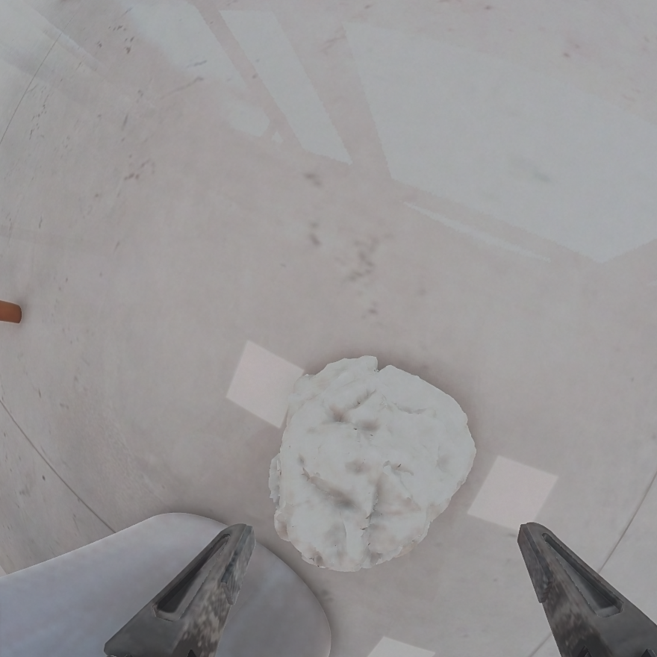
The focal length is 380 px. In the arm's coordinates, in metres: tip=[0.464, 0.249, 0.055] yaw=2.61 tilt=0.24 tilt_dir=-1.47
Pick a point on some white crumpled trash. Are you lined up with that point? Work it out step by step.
White crumpled trash: pixel (340, 473)
Spot straight below the gripper: (393, 520)
Gap right in the picture ≈ -0.019 m
Gap up in the picture ≈ 0.021 m
Picture right, in the arm's axes = (cos(yaw), sin(yaw)) = (cos(2.61), sin(2.61)) = (-0.862, 0.507)
Picture up, in the arm's axes = (-sin(yaw), cos(yaw)) = (-0.507, -0.862)
Move = gap right × picture right + gap up × picture up = -0.019 × (-0.862, 0.507) + 0.021 × (-0.507, -0.862) = (0.006, -0.028) m
Target = tip + move = (0.464, 0.249) + (0.006, -0.028) = (0.470, 0.221) m
Length of the move = √(0.006² + (-0.028)²) = 0.029 m
Lined up (within 0.02 m)? 0.029 ≥ 0.02, so no
